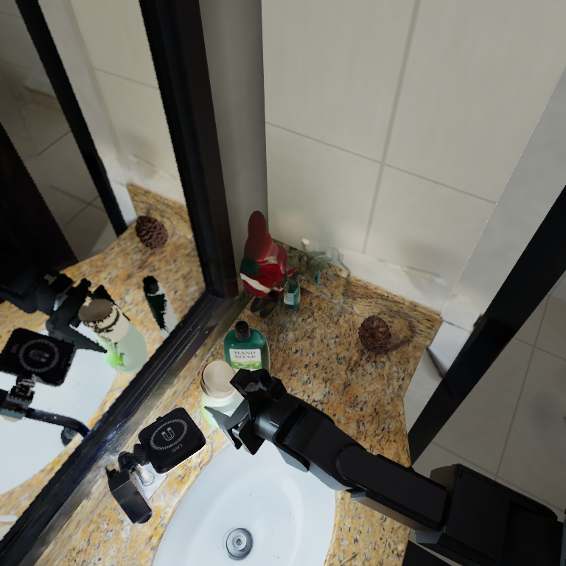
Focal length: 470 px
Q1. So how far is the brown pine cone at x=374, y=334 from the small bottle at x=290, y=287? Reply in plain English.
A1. The real-world distance between the brown pine cone at x=374, y=334 and the small bottle at x=290, y=287 is approximately 19 cm.

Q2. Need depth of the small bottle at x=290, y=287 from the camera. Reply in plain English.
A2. The picture puts the small bottle at x=290, y=287 at a depth of 93 cm.

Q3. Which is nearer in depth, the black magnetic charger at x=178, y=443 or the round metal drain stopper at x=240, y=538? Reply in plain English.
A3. Of the two, the black magnetic charger at x=178, y=443 and the round metal drain stopper at x=240, y=538, the one nearest the camera is the black magnetic charger.

